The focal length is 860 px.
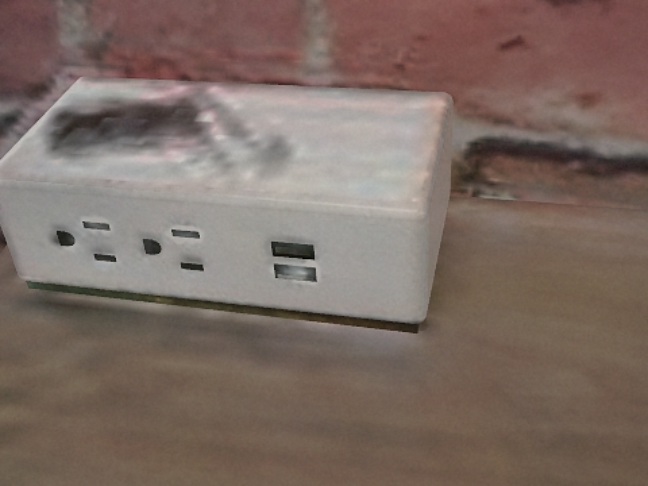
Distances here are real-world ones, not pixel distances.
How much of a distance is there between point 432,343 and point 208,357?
0.226 feet

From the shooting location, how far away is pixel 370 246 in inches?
9.70

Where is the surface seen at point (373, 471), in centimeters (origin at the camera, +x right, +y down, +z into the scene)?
(1.3, 6.1, 22.7)

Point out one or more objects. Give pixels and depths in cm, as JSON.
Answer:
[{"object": "white box", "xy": [164, 157], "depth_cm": 26.6}]

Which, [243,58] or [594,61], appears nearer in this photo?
[594,61]

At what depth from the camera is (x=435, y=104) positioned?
28.2 centimetres

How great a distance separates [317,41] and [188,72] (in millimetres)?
55

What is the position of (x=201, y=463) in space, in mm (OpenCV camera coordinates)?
(-33, 60, 232)

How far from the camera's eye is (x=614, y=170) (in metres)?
0.323

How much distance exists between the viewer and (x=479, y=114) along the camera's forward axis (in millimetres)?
324

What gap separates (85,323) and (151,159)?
5.9 cm

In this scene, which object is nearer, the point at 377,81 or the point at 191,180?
the point at 191,180

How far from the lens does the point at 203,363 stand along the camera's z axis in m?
0.261

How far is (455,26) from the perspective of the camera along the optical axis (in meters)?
0.300

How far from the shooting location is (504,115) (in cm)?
32.2

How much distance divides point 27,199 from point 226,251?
6.5 centimetres

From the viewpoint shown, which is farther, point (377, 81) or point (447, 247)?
point (377, 81)

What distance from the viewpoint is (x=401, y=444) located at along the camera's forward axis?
23.3 cm
